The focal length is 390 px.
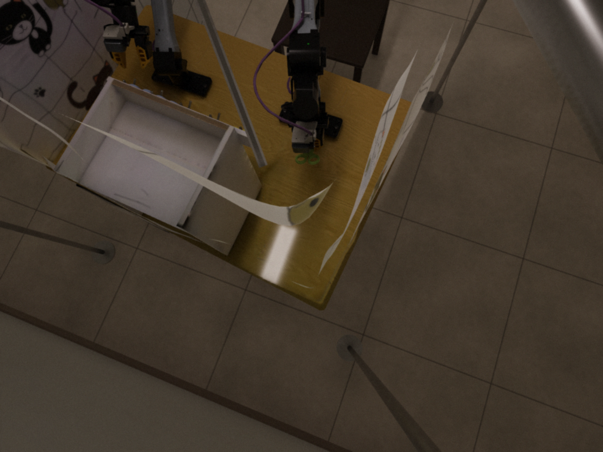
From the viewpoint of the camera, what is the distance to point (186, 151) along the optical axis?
903 mm

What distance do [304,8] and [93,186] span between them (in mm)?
635

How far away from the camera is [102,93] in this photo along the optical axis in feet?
2.85

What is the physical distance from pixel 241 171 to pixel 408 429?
2.269ft

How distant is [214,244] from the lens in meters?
1.01

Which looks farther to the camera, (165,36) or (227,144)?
(165,36)

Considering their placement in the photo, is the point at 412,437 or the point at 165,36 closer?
the point at 412,437

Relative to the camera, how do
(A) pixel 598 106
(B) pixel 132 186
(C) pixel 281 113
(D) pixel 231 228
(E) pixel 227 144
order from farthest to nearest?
1. (C) pixel 281 113
2. (D) pixel 231 228
3. (B) pixel 132 186
4. (E) pixel 227 144
5. (A) pixel 598 106

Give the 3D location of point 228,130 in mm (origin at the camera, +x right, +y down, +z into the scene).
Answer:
(-158, -206, 831)

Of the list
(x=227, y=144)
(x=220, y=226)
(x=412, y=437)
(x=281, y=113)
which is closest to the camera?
(x=412, y=437)

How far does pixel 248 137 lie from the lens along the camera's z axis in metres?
0.12

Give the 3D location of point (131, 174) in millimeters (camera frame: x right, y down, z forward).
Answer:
(-396, -120, 898)

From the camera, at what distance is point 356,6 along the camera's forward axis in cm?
167.8

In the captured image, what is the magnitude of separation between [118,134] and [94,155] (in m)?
0.07

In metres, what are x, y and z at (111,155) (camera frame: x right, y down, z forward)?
(-0.447, -0.166, 0.911)

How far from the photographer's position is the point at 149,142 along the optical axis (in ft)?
3.00

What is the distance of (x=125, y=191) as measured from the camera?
2.918 feet

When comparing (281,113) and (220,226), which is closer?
(220,226)

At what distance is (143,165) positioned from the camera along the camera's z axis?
901 millimetres

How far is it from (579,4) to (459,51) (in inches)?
71.47

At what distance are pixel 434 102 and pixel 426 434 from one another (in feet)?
6.17

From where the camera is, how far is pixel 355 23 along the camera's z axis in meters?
1.66
